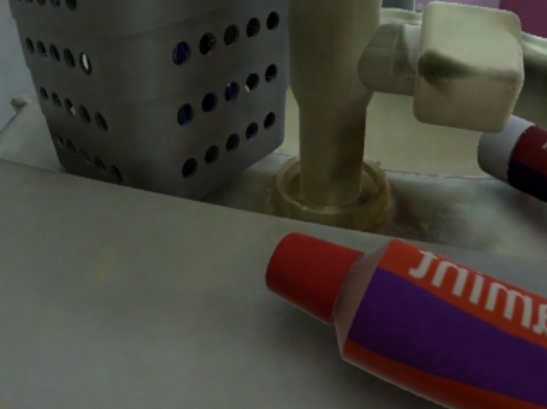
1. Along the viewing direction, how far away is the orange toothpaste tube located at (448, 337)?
approximately 3.3in
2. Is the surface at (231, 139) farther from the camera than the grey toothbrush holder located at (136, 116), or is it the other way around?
the surface at (231, 139)
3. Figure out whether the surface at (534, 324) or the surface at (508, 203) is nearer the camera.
the surface at (534, 324)
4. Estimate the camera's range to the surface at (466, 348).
approximately 3.2in
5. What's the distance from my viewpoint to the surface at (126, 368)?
approximately 4.4in
